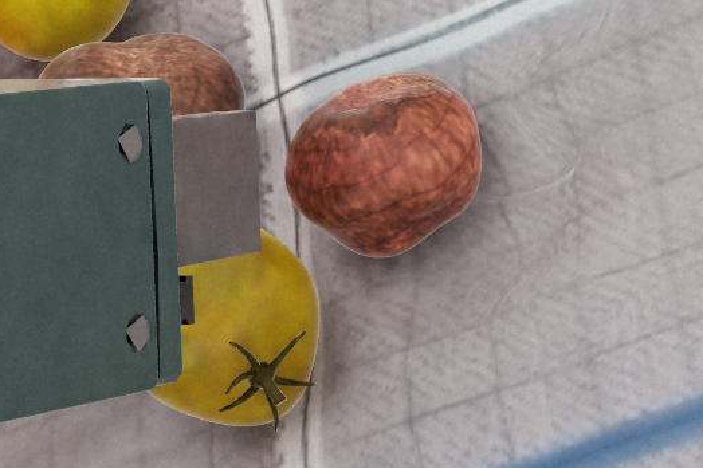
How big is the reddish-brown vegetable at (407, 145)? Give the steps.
Actual span ≈ 3.6 cm
Edge pixels: (307, 218), (467, 103)
Span in the image = √((467 - 307)² + (218 - 103)²) = 197 px
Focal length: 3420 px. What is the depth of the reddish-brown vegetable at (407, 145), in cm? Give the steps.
Depth = focal length × actual span / span in the image = 3420 × 3.6 / 197 = 62.5 cm
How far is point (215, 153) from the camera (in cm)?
56.8
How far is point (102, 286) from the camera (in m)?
0.471
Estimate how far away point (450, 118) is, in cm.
61.3
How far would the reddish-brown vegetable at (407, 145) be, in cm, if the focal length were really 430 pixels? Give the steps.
Depth = focal length × actual span / span in the image = 430 × 3.6 / 197 = 7.9 cm
